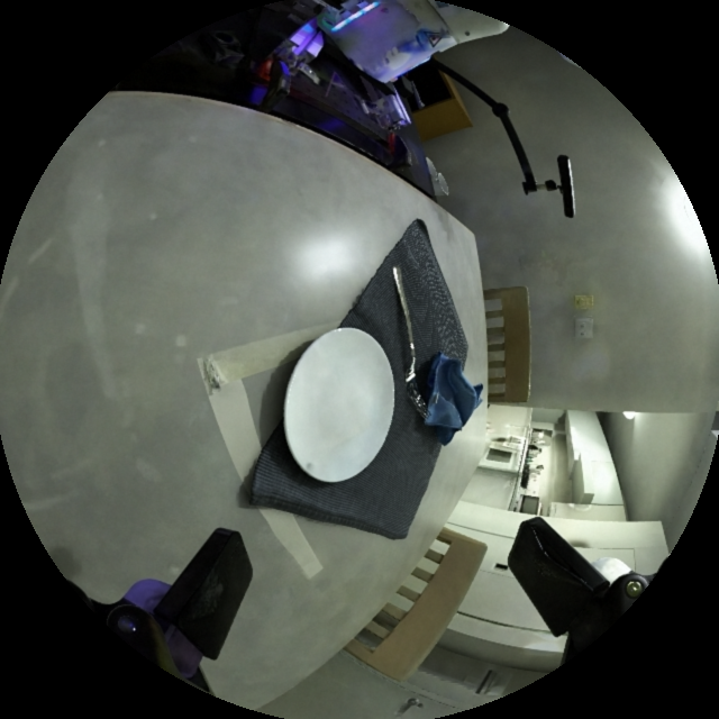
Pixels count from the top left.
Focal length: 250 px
How much depth separates the spot at x=328, y=457 from the blue cloth napkin located at x=457, y=392? (Unit: cm) Number only.
15.5

Depth reading at the spot at x=436, y=443? (Unit: cm) Number only.
41.1

What's the range from the camera to the wooden chair located at x=421, y=618? (Unit: cm) Number only.
33.3

The white plate located at x=328, y=407 or the fork located at x=409, y=379, farther from camera?
fork

how far apart the spot at x=328, y=457 and the fork located at x=409, y=379
(Unit: cm) Number only.
15.9

which of the spot at x=617, y=373 and the spot at x=446, y=223 does the camera see from farther away
spot at x=617, y=373

Kindly provide the distance between the spot at x=233, y=474 and the blue cloth napkin located at x=457, y=392. (Unit: cm) Number only.
32.0

Camera distance of the spot at x=454, y=119? (Unit: cm) Number only.
103.1

